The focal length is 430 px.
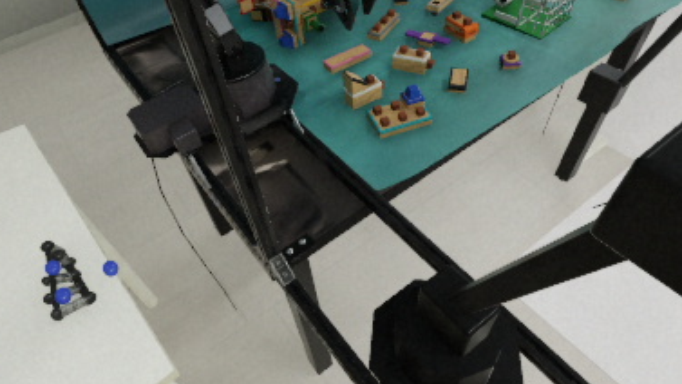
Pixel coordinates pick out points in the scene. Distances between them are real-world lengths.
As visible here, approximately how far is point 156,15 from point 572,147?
4.323 ft

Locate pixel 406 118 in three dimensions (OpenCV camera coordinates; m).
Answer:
(0.105, -0.121, 0.727)

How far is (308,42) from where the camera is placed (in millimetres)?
939

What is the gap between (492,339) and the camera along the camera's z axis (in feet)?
1.376

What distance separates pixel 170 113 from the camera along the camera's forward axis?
69.5 cm

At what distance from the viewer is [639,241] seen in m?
0.182

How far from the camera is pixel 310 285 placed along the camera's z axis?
83.7cm

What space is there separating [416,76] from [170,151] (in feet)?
1.543

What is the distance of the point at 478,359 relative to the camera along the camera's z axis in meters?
0.408

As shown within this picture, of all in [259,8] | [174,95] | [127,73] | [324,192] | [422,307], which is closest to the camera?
[422,307]

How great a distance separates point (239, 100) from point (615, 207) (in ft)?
2.050

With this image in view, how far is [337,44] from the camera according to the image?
0.926 metres

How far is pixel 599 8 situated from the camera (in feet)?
3.091

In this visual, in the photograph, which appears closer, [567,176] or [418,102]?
[418,102]

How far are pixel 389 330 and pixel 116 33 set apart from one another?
0.887m

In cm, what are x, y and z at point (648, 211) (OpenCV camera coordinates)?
(11.7, 0.8, 17.2)

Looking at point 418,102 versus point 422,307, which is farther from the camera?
point 418,102
